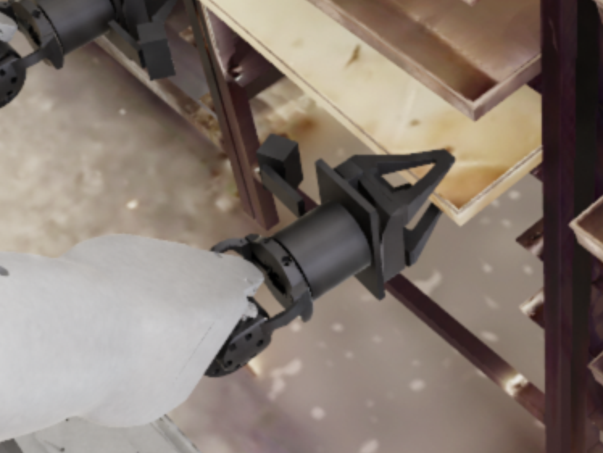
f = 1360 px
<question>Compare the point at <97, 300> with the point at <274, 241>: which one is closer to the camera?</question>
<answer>the point at <97, 300></answer>
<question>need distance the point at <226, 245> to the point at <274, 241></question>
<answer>37 mm</answer>
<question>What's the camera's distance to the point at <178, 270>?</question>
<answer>879 mm</answer>
